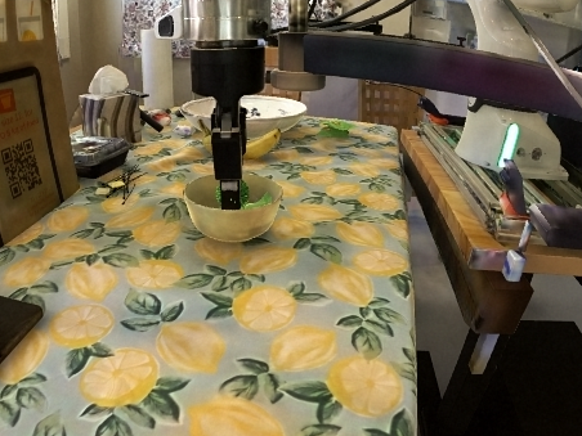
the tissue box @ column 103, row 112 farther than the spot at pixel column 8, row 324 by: 56.5 cm
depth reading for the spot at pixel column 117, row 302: 49.3 cm
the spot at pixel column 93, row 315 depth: 46.8 cm
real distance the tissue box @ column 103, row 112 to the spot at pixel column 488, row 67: 94.9 cm
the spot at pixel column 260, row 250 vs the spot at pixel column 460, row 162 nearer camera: The spot at pixel column 260, row 250
